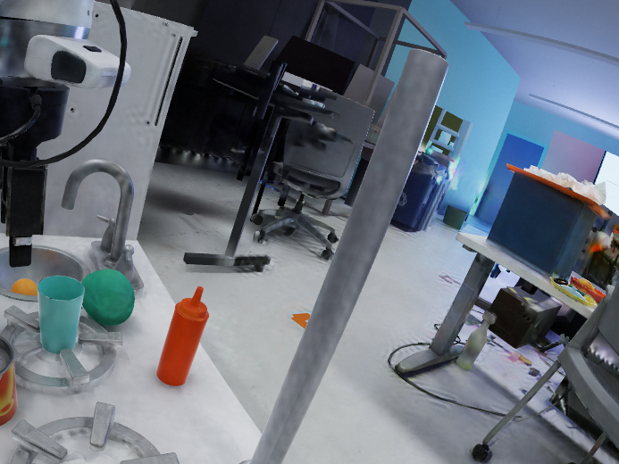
1. Of the grey faucet at [124, 187] and the red bottle at [177, 371], is the latter farther from the camera?
(A) Yes (B) No
(B)
2. The spot at pixel [60, 197] is how far from the camera?
(A) 33.8 cm (B) 59.2 cm
(B)
3. What's the z-distance of the spot at pixel [53, 8] from the camera?
(A) 112.5 cm (B) 239.3 cm (C) 24.9 cm (D) 52.9 cm
(C)
4. Camera-to-teal cup at [66, 294] range?
(A) 9.4 cm (B) 18.7 cm (C) 37.4 cm
(C)
5. Is distance camera to the blue box at [547, 212] smaller than 50 cm?
(A) No (B) Yes
(A)
